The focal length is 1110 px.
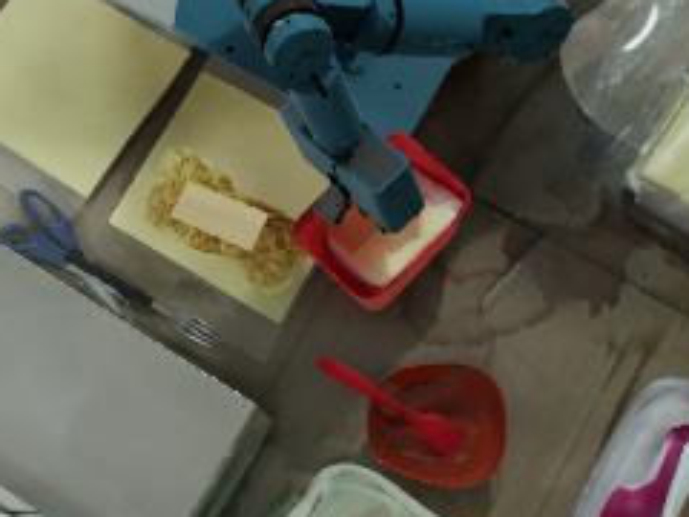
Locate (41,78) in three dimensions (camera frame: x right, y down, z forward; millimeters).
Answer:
(-363, -214, 1303)

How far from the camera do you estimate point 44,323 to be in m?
1.066

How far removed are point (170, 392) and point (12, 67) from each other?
500mm

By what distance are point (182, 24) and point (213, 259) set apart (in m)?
0.851

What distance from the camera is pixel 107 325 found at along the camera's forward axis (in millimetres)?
1062

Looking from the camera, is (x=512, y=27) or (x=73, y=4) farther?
(x=73, y=4)

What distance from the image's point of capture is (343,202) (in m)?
1.070

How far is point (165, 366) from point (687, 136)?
60.3cm

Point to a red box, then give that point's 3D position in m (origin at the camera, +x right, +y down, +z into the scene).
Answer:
(308,228), at (-0.038, -0.032, 1.160)

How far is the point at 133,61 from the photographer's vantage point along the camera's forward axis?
130.2cm

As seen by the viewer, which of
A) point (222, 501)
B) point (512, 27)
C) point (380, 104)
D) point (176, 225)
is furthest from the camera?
point (380, 104)

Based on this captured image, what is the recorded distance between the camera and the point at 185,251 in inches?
49.14

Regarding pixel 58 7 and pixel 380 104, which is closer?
pixel 58 7

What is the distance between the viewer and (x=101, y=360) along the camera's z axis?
3.462 ft

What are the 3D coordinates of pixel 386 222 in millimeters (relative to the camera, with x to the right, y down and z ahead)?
(39, -34, 1037)

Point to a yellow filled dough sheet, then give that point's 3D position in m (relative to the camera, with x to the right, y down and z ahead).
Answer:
(279, 173), at (-0.074, -0.097, 1.263)

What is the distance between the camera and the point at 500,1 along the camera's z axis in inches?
40.86

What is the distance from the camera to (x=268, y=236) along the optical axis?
1239 millimetres

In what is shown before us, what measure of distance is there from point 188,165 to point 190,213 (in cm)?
6.0
